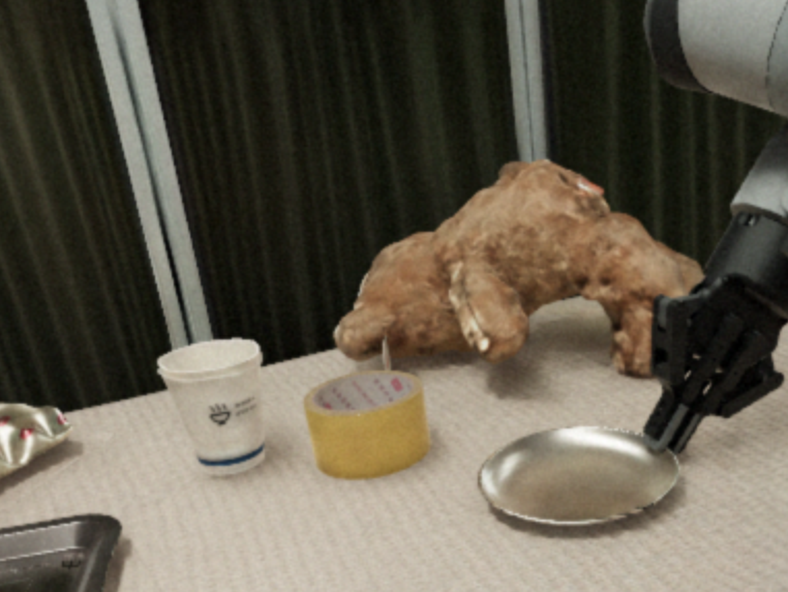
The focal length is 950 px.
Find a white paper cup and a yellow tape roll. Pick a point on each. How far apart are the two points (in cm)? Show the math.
White paper cup: pixel (222, 352), depth ≈ 76.1 cm
Yellow tape roll: pixel (365, 444), depth ≈ 69.9 cm
Difference in the image plane ≈ 14.3 cm
Depth difference = 76.1 − 69.9 = 6.2 cm
Total distance = √(difference in the image plane² + depth difference²) = √(14.3² + 6.2²) = 15.6 cm
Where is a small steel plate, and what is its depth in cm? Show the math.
Pixel: (590, 458)
Edge pixels: (477, 476), (678, 476)
Size in pixels = 678 − 477 = 201 px
True size ≈ 13.8 cm
Distance = focal length × true size / size in pixels = 950 × 13.8 / 201 = 65.2 cm
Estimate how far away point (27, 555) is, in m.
0.651
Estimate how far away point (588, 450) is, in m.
0.710
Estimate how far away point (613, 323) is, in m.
0.848
